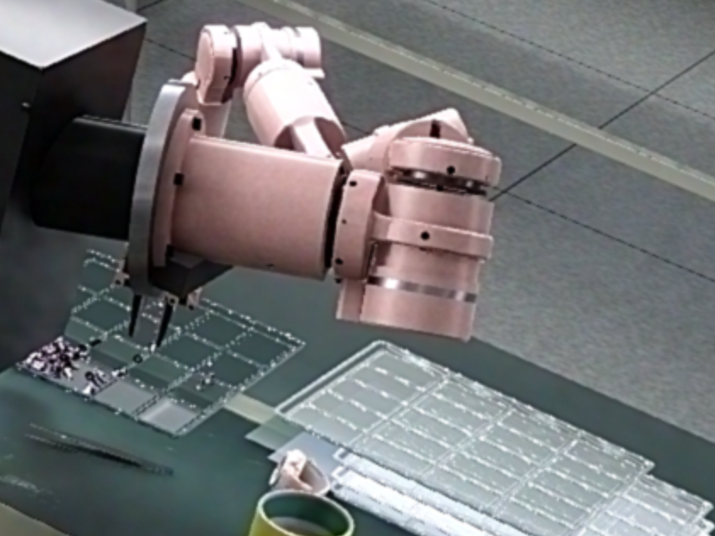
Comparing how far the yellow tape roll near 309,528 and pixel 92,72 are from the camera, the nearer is pixel 92,72.
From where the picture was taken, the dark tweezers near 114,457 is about 3.27 meters away.
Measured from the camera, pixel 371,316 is 2.73 meters away.
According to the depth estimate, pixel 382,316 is 2.72 meters from the camera.
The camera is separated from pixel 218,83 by 3.23 meters.
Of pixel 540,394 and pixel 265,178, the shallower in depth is pixel 265,178.
